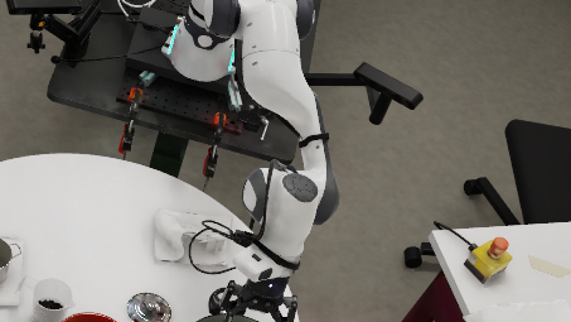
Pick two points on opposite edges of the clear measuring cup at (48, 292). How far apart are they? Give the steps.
Physical span ≈ 8.6 cm
Edges: (32, 309), (61, 280)
Span in the image = √((61 - 32)² + (309 - 280)²) = 41 px
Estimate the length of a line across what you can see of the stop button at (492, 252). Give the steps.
Physical span ≈ 11.4 cm
Edges: (471, 273), (505, 240)
Span in the image = √((505 - 471)² + (273 - 240)²) = 47 px
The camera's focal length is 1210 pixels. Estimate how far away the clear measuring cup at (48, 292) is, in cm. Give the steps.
Depth = focal length · physical span / span in the image = 1210 · 8.6 / 41 = 253.8 cm
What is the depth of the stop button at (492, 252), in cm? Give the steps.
Depth = focal length · physical span / span in the image = 1210 · 11.4 / 47 = 293.5 cm
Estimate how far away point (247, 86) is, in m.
2.29
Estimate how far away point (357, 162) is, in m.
4.14
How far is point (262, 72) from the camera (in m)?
2.25
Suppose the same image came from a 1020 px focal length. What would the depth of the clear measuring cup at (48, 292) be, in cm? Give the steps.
Depth = focal length · physical span / span in the image = 1020 · 8.6 / 41 = 214.0 cm
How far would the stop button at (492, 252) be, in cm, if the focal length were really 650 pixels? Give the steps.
Depth = focal length · physical span / span in the image = 650 · 11.4 / 47 = 157.7 cm
